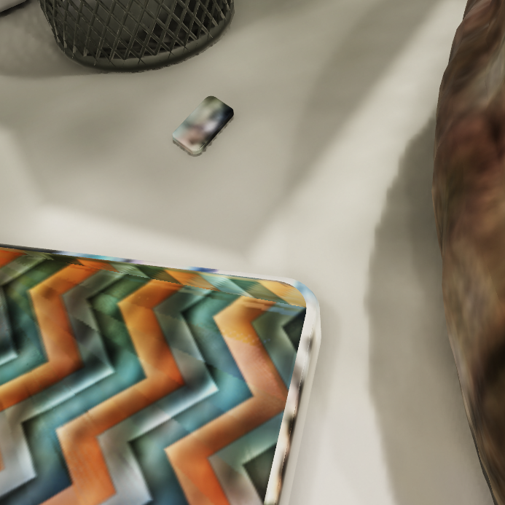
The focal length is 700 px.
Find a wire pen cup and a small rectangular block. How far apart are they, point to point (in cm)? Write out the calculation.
Wire pen cup: at (119, 30), depth ≈ 23.3 cm
Small rectangular block: at (197, 138), depth ≈ 21.3 cm
Gap in the image plane ≈ 4.7 cm
Depth gap = 23.3 - 21.3 = 2.0 cm
Total distance = √(gap in the image plane² + depth gap²) = √(4.7² + 2.0²) = 5.1 cm
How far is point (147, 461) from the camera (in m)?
0.13
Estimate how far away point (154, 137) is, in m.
0.22
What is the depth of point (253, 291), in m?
0.15
